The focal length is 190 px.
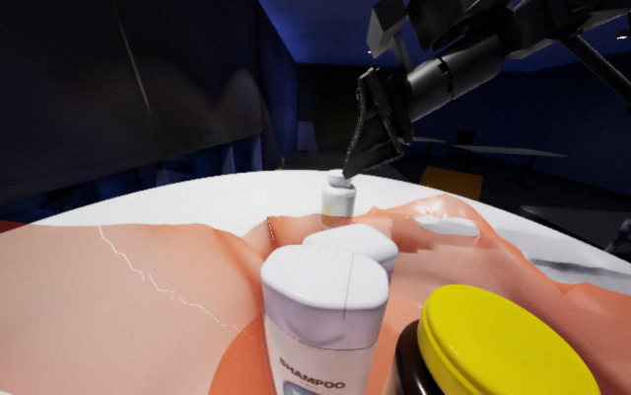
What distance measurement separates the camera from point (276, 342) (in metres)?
0.08

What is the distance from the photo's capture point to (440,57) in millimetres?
214

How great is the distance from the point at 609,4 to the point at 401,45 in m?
0.16

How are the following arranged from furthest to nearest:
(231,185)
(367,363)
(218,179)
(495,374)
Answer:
(218,179) > (231,185) > (367,363) > (495,374)

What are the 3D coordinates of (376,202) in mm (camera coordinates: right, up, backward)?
(136, -12, -423)

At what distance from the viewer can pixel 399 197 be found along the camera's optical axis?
46.0cm

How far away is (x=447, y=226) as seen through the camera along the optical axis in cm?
33.5

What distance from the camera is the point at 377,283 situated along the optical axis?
64 millimetres

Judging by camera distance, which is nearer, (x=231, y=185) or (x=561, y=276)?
(x=561, y=276)

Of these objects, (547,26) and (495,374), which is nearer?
(495,374)

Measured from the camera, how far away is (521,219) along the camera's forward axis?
0.37 m

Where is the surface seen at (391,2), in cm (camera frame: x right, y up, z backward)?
(7.4, 18.9, -18.3)

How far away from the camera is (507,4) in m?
0.18

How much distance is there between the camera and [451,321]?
0.202 feet

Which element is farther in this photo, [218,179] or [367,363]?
[218,179]

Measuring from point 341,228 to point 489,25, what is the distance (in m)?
0.27

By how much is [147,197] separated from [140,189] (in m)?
1.20

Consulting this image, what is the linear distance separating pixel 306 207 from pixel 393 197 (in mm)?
222

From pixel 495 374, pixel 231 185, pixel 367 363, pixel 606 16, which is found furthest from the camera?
pixel 231 185

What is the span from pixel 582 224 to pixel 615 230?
0.146 ft

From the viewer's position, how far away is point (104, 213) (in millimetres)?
346

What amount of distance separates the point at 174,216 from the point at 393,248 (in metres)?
0.38

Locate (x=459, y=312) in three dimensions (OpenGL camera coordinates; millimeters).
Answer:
(49, -39, -64)
